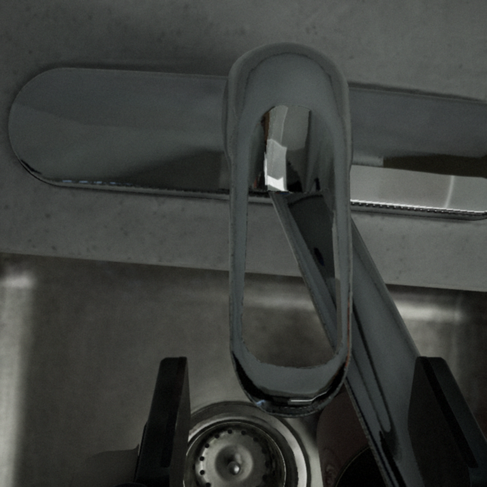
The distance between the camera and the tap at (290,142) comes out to 17.8cm.
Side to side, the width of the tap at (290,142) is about 3.4cm.
